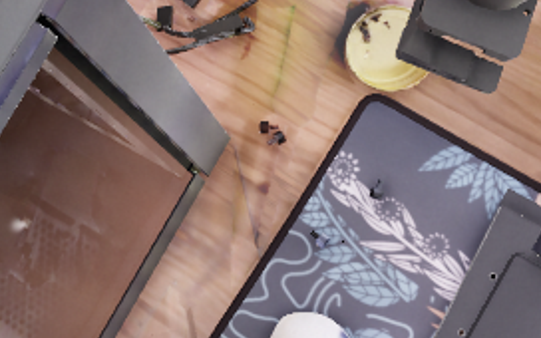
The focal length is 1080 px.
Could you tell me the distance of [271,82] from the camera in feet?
2.818

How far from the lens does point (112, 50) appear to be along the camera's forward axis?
562 millimetres

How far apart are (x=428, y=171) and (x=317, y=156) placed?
0.280 feet

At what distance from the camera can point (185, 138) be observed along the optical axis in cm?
74.9

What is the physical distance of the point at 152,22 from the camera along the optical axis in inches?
33.56

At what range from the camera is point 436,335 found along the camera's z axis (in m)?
0.791

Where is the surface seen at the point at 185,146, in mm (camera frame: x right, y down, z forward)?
(-59, -16, 758)

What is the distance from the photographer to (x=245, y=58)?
0.866m

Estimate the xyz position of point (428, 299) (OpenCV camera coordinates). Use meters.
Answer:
(0.115, 0.094, 0.806)

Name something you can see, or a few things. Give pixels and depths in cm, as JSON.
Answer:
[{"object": "black drive bracket", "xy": [536, 317], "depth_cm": 77.9}]

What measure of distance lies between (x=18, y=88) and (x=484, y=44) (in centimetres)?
29.9

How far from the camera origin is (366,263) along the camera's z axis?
2.680ft

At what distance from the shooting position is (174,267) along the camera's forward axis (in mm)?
840
